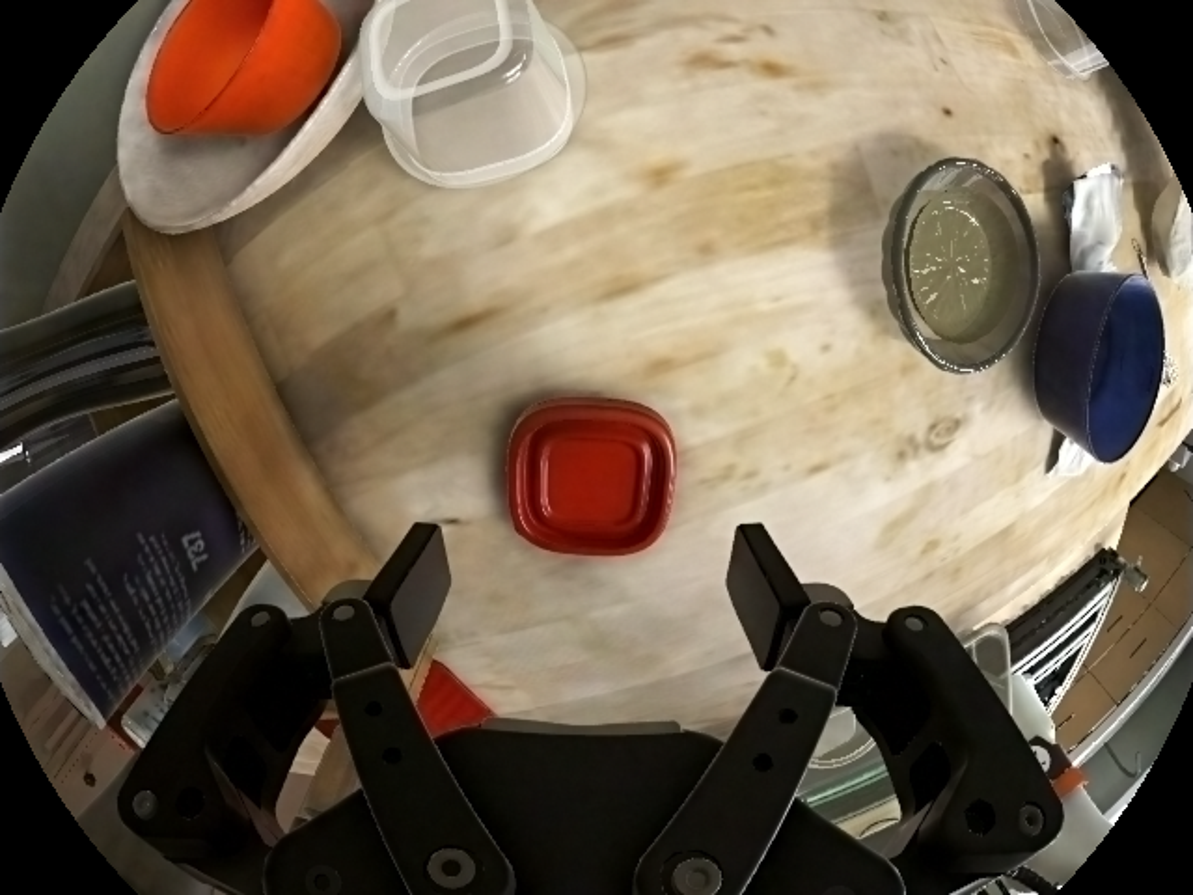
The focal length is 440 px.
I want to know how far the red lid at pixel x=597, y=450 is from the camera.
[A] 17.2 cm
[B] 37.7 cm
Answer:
A
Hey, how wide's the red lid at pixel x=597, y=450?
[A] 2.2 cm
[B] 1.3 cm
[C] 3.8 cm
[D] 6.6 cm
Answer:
D
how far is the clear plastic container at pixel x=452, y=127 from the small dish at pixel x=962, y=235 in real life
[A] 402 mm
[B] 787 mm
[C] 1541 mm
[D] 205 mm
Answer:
D
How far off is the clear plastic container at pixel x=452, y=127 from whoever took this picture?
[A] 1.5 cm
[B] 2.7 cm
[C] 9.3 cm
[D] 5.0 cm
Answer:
C
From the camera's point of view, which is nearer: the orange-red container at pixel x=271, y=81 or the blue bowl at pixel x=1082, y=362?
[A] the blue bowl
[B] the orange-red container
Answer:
B
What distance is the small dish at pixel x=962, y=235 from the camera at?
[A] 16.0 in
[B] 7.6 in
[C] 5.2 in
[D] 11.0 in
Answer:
C
